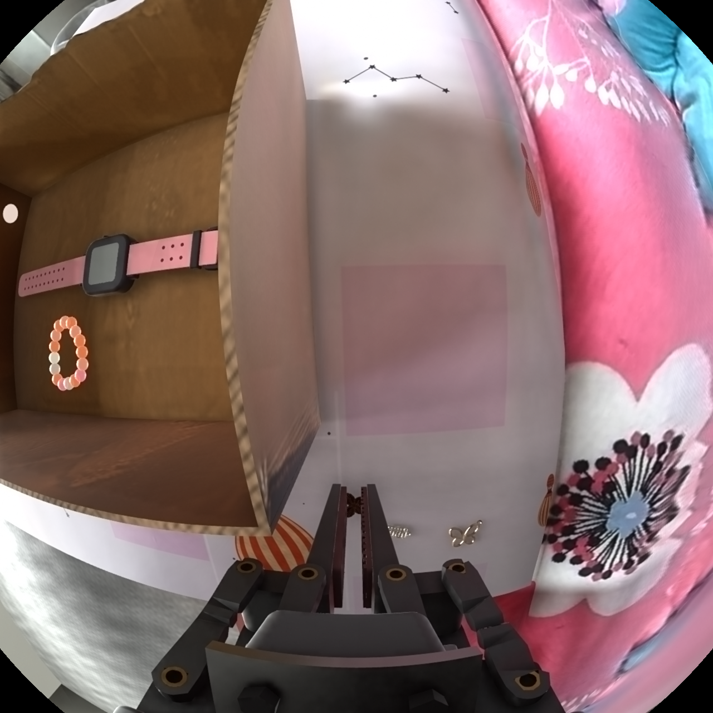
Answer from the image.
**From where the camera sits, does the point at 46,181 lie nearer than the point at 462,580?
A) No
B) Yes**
A

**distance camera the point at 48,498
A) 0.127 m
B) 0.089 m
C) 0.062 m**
C

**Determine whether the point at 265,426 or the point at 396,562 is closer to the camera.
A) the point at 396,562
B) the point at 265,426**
B

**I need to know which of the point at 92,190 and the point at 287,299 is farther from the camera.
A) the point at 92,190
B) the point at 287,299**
A

